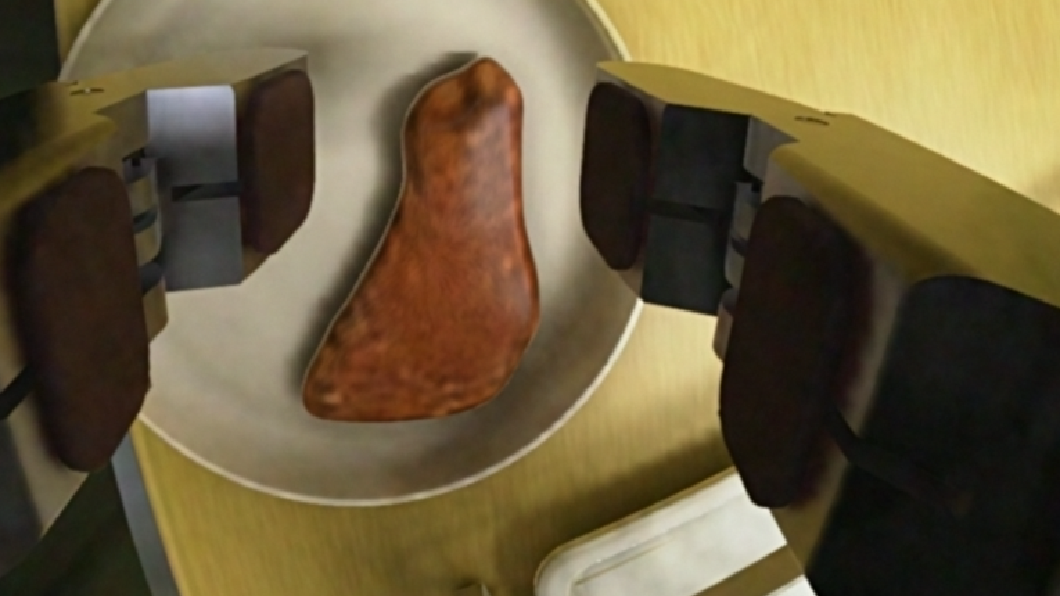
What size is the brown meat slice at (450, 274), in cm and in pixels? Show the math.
Physical size ≈ 12.4 cm
Edges: (393, 422), (522, 92)
Size in pixels = sqrt((522 - 393)^2 + (422 - 92)^2) = 354 px
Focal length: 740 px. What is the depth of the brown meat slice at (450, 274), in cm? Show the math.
Distance = focal length * physical size / size in pixels = 740 * 12.4 / 354 = 25.9 cm
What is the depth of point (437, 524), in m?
0.28
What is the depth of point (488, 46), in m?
0.26
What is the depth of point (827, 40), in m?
0.26
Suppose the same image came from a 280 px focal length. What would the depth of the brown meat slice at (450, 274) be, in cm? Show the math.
Distance = focal length * physical size / size in pixels = 280 * 12.4 / 354 = 9.8 cm
